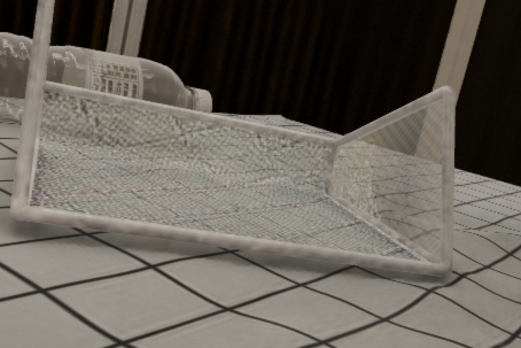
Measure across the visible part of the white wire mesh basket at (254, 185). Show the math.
True span ≈ 20.3 cm
Edges: (24, 99), (454, 157)
Span in pixels = √((454 - 24)² + (157 - 99)²) = 434 px
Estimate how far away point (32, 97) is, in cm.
23.9
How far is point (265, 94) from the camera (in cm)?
96.1
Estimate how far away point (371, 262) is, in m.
0.278
